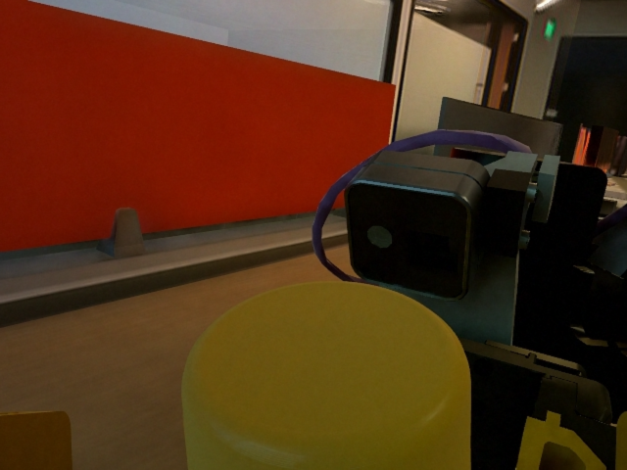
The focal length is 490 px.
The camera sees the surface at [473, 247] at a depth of 6 in.
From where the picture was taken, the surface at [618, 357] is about 9 in away.
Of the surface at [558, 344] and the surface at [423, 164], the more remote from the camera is the surface at [558, 344].
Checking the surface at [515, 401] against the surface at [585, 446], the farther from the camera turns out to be the surface at [515, 401].
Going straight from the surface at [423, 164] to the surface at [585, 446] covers 4 in.
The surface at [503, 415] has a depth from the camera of 7 in.
